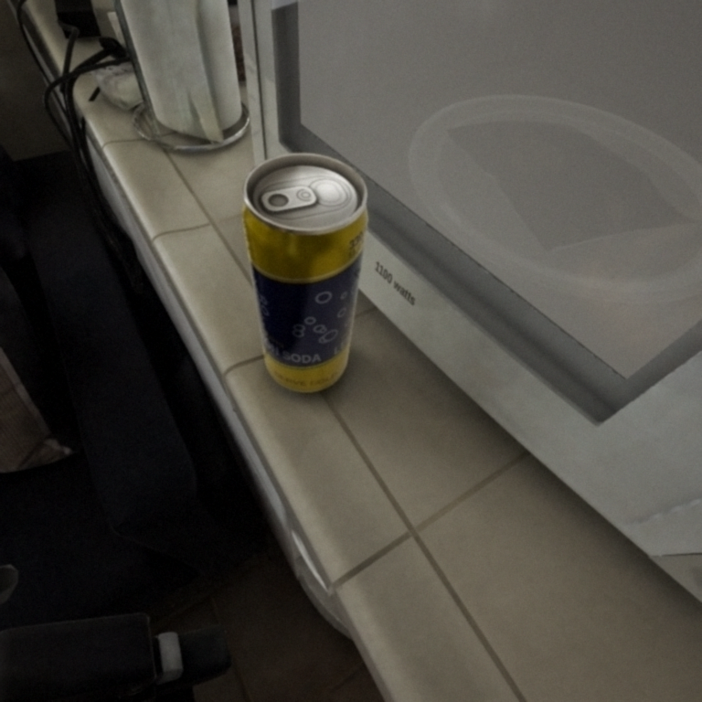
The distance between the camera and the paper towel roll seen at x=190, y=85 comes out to 40.1 centimetres.
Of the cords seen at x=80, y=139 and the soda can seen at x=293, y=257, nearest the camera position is the soda can.
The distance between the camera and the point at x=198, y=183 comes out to 41.5 centimetres.
